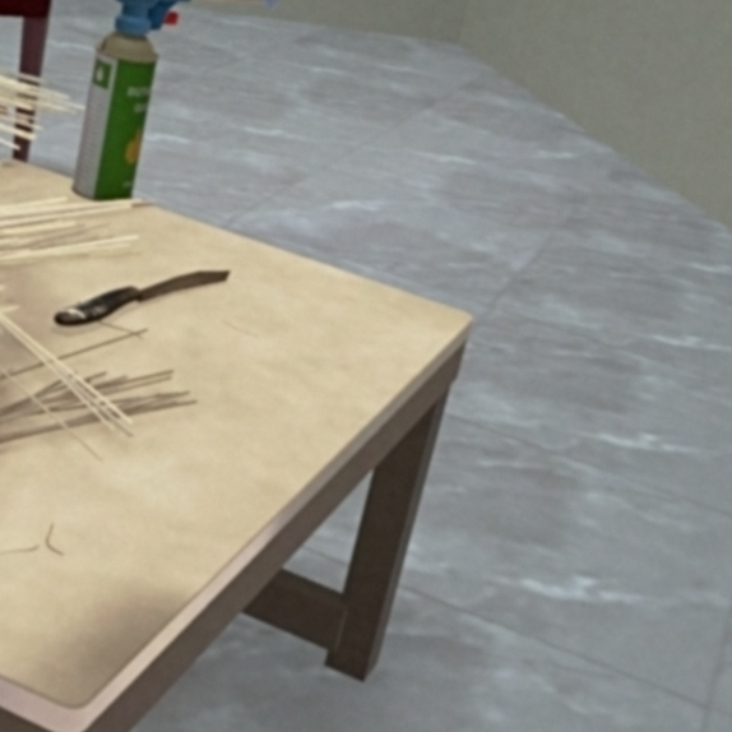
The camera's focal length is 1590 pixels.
### How far is the blowtorch seen at x=117, y=50 from where the picture was taken?
A: 75cm
B: 162cm
C: 350cm
D: 759cm
B

### How far is point x=77, y=253 from where the picture was taken?
A: 288cm
B: 151cm
C: 80cm
D: 546cm
B

### How far is point x=38, y=352 from where the picture was taken?
A: 269cm
B: 60cm
C: 127cm
C

### How far is point x=26, y=236 from where the picture was taken?
A: 153cm
B: 74cm
A

### How far is point x=93, y=166 from where the picture was taken?
A: 26cm
B: 49cm
C: 166cm
D: 90cm
C

### How far is point x=70, y=353 from where the picture was taken?
A: 92cm
B: 129cm
C: 65cm
B

### Tell me how far it is between the blowtorch seen at x=117, y=50 and point x=26, y=236.
A: 36cm
B: 23cm
B

